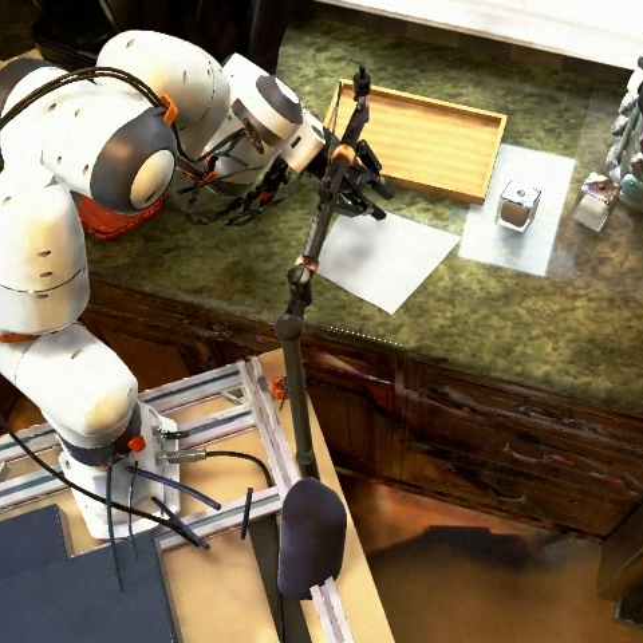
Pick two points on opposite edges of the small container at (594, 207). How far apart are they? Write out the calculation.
Real size ≈ 6.1 cm
Opposite edges: (576, 201), (612, 213)
Apparent size = √((612 - 576)² + (213 - 201)²) = 38 px
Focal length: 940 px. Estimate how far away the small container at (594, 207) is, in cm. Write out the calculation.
Distance from the camera = focal length · real size / apparent size = 940 · 6.1 / 38 = 150.9 cm
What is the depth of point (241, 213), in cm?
152.6
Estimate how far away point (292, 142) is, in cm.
142.8
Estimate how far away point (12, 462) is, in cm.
153.8
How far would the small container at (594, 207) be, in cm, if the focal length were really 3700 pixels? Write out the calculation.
Distance from the camera = focal length · real size / apparent size = 3700 · 6.1 / 38 = 593.9 cm
